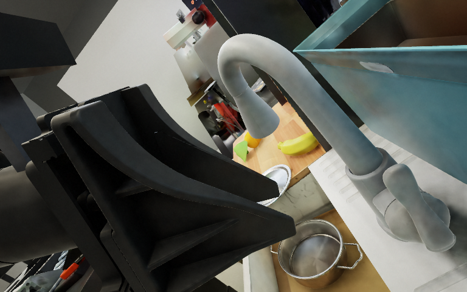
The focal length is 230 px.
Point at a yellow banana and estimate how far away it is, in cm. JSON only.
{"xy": [302, 148], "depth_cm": 38.8}
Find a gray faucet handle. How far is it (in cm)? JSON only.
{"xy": [421, 212], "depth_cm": 13.3}
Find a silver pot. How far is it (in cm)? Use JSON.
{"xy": [319, 258], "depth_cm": 34.0}
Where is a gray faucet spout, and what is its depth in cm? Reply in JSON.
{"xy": [317, 103], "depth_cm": 15.6}
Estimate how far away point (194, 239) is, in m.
0.11
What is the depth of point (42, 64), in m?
0.12
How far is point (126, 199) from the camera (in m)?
0.10
